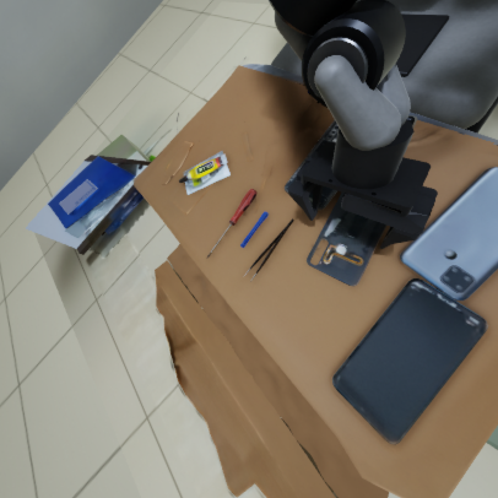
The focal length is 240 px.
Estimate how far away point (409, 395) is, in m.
0.255
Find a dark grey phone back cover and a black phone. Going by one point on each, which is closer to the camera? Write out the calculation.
Dark grey phone back cover: pixel (355, 239), depth: about 33.6 cm
Black phone: pixel (388, 388), depth: about 26.4 cm
Compare the depths: 26.4 < 33.6
Closer: black phone
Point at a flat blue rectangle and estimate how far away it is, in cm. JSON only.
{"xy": [109, 176], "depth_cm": 83.0}
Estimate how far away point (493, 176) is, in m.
0.292
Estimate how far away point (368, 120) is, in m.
0.174
